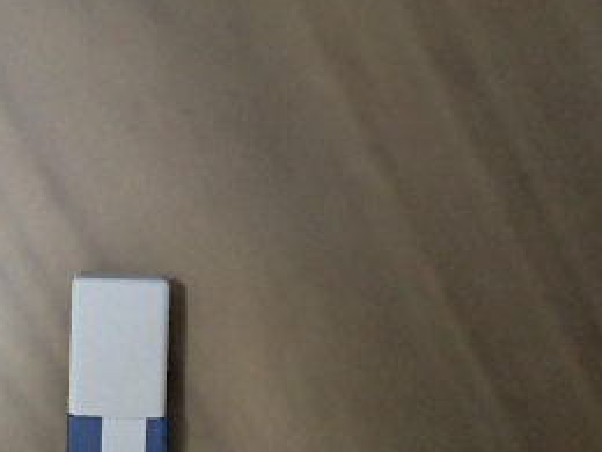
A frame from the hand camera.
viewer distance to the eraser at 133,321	158 millimetres
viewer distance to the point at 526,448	174 millimetres
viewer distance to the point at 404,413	171 millimetres
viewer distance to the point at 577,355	174 millimetres
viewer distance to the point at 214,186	165 millimetres
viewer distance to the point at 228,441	169 millimetres
